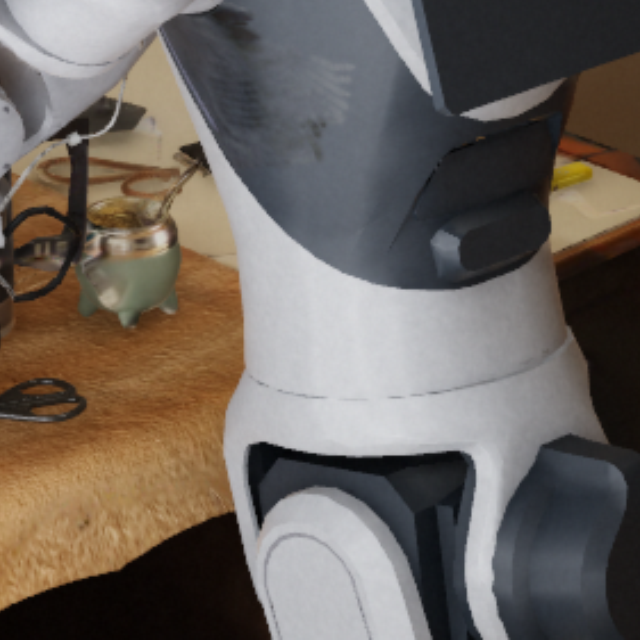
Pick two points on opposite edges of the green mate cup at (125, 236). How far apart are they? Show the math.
Actual size ≈ 7.3 cm
Edges: (86, 230), (179, 246)
Apparent size = √((179 - 86)² + (246 - 230)²) = 94 px
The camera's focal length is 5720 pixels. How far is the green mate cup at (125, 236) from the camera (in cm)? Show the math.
Distance = focal length · actual size / apparent size = 5720 · 7.3 / 94 = 444.2 cm
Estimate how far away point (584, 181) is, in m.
4.677
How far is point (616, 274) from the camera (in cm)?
461.8
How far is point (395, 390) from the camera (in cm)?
382.0
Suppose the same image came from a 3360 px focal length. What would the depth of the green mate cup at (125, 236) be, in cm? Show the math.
Distance = focal length · actual size / apparent size = 3360 · 7.3 / 94 = 260.9 cm
